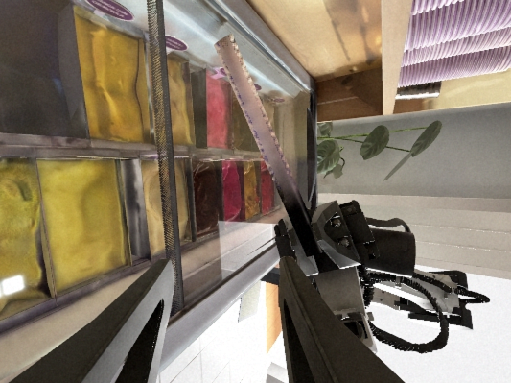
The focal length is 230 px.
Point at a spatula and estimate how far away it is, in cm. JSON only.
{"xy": [288, 185], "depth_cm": 18.7}
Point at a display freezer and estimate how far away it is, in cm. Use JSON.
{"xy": [203, 310], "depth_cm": 38.6}
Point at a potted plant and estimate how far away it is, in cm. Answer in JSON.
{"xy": [376, 137], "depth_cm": 163.4}
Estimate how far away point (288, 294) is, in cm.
7.6
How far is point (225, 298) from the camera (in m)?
0.438
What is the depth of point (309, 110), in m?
0.932
